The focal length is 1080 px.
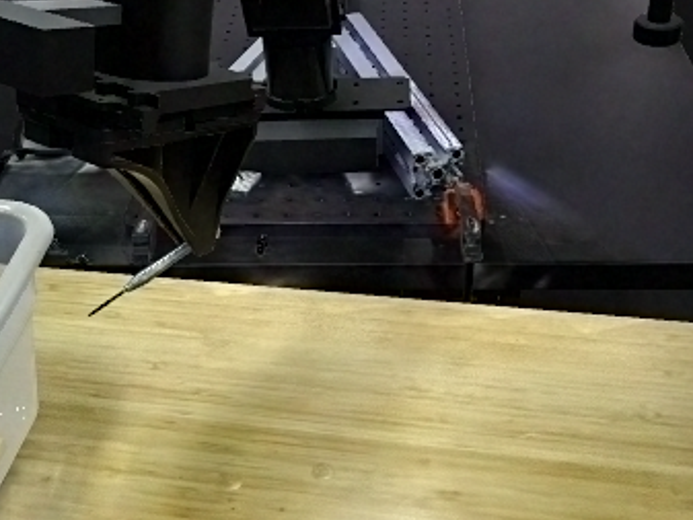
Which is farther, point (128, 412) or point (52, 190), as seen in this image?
point (52, 190)

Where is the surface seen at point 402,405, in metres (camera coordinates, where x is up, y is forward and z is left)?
(-0.093, 0.690, -0.035)

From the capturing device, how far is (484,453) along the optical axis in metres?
0.651

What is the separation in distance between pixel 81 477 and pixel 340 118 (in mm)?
444

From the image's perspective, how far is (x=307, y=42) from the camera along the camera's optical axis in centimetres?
94.6

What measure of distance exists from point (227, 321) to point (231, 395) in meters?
0.083

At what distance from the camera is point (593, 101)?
109.7cm

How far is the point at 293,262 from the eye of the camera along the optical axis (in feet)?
2.868

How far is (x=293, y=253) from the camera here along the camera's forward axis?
0.884 m

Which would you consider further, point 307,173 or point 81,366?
point 307,173

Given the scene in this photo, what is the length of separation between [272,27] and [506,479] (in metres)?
0.462

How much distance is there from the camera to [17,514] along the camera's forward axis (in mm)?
621

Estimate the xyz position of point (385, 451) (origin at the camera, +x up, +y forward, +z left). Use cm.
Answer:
(-11.6, 65.6, -2.4)

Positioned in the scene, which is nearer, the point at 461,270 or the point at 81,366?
the point at 81,366

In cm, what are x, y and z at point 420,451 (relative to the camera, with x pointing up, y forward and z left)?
(-11.6, 65.5, -4.5)

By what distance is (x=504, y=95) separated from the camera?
3.661 feet

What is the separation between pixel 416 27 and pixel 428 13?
0.149ft

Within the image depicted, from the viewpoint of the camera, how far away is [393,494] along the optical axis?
62.5cm

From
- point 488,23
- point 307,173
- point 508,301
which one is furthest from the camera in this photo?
point 508,301

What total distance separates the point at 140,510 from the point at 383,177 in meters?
0.429

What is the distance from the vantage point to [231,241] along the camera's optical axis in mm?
903

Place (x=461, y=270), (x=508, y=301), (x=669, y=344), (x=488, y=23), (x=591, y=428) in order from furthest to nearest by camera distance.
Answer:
(x=508, y=301) > (x=488, y=23) > (x=461, y=270) > (x=669, y=344) > (x=591, y=428)

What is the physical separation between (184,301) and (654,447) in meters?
0.349
